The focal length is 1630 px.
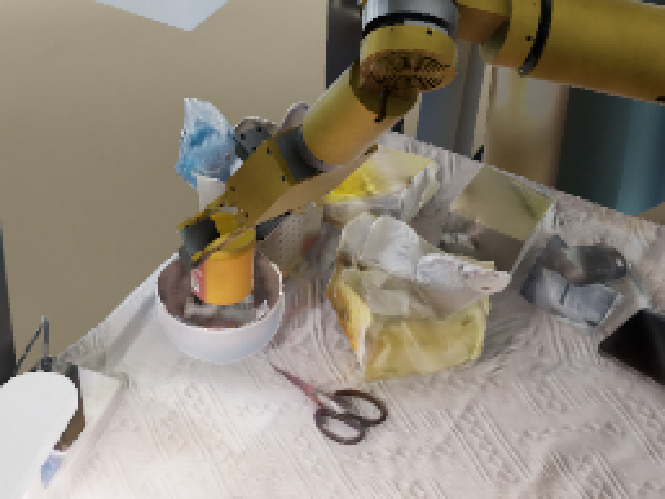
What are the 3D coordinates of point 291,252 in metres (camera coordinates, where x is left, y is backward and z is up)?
(0.039, -1.525, -0.002)

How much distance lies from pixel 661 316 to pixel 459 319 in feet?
0.632

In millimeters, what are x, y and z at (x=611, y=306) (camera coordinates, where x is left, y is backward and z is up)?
(-252, -1513, -50)

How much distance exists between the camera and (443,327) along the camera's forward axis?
1.446 m

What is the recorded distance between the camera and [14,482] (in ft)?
3.290

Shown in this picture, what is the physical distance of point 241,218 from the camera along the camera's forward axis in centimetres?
126.6

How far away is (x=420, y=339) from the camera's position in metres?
1.435

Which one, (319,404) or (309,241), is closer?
(319,404)

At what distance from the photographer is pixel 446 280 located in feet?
4.634

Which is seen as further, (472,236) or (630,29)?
(472,236)

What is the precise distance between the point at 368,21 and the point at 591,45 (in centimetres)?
14.8

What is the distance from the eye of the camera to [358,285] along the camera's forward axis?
1454 millimetres

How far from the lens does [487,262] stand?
59.21 inches

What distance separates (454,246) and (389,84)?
46.8 cm

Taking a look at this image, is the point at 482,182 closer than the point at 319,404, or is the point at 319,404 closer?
the point at 319,404

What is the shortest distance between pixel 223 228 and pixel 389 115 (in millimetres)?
334

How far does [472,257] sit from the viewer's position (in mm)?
1530
